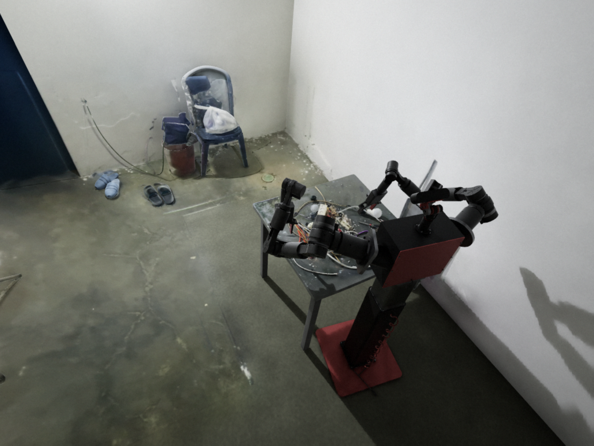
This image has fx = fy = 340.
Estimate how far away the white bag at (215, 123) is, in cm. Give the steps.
Actual span: about 23.4 cm
Edge pixels: (215, 133), (217, 108)
Apparent span = sqrt((217 - 215)^2 + (133 - 108)^2) = 25 px
Depth = focal length * actual span / apparent span = 340 * 23.4 / 25 = 318.2 cm
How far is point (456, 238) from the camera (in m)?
1.402
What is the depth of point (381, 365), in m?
2.298
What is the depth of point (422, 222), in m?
1.381
